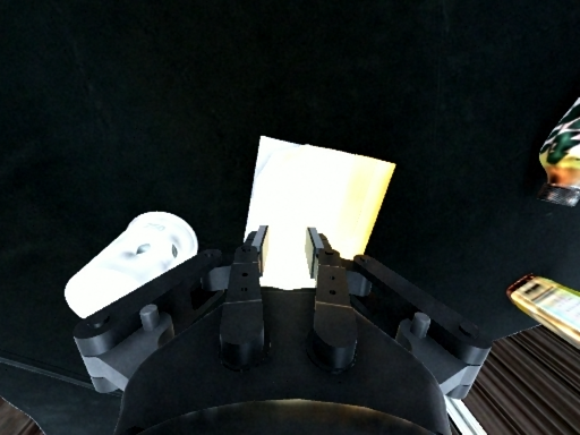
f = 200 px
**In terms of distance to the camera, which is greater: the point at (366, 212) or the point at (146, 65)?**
The point at (366, 212)

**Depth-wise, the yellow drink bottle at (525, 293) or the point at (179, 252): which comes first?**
The point at (179, 252)

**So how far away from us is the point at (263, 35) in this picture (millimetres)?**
176 millimetres

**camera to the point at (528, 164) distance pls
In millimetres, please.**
256 millimetres

